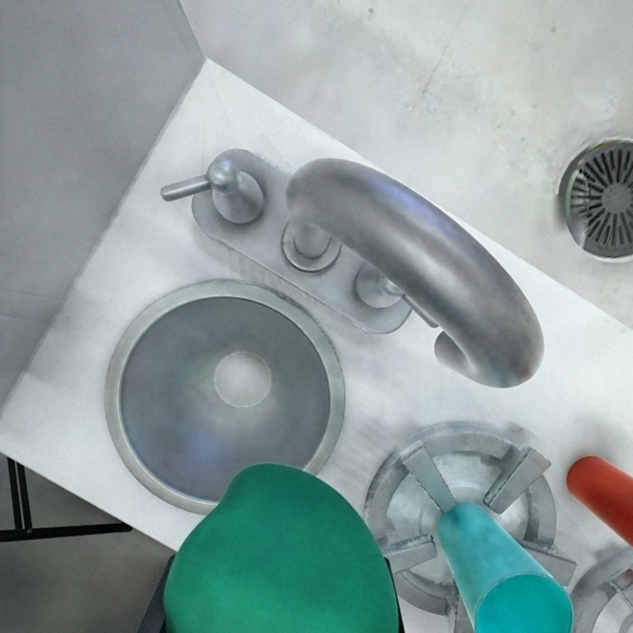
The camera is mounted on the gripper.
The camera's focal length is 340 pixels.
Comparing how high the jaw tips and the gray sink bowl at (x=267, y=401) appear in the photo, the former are lower.
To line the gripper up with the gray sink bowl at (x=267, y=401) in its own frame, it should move 3.2 cm left and 4.6 cm down.
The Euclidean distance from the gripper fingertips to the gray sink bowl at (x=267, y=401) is 19.2 cm.
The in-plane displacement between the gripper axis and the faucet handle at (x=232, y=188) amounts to 3.1 cm left and 12.1 cm up.
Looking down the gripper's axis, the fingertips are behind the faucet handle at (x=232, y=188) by 9.8 cm.
